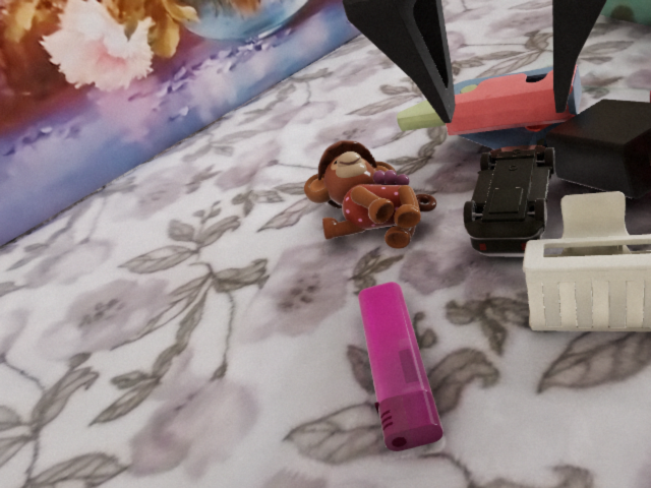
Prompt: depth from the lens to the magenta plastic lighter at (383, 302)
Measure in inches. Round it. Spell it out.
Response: ten inches

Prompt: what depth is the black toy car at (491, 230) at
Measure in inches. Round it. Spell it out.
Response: ten inches

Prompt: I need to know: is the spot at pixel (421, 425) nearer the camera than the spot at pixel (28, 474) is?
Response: yep

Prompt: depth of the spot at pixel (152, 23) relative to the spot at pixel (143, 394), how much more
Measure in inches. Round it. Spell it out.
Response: nine inches

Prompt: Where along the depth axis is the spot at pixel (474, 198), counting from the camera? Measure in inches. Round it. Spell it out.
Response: eleven inches

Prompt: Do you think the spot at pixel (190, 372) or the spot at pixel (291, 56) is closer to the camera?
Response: the spot at pixel (190, 372)

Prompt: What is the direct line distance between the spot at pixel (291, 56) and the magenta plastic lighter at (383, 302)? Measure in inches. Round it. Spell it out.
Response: sixteen inches

